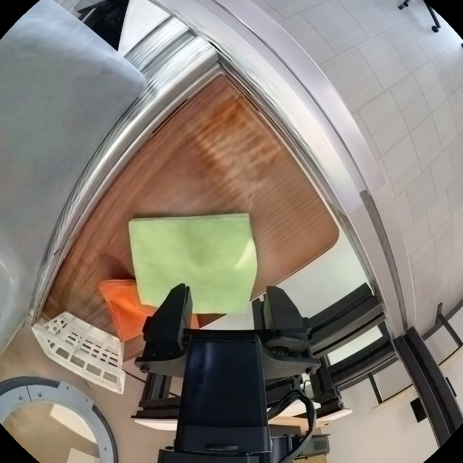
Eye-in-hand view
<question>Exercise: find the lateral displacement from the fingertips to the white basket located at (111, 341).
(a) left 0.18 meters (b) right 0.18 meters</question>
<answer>a</answer>
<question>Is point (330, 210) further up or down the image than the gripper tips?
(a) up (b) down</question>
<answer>a</answer>
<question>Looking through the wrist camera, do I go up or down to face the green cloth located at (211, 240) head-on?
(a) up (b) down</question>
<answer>a</answer>
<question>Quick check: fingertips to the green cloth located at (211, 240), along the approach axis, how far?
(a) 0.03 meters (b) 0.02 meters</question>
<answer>a</answer>
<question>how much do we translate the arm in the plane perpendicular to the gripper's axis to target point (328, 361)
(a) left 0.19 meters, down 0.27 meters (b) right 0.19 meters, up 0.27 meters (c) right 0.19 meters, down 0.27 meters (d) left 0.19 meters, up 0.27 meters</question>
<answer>c</answer>
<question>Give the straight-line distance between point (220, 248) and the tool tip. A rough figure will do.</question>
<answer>0.04 meters.</answer>
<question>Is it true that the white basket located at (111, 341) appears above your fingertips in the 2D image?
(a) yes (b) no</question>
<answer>b</answer>
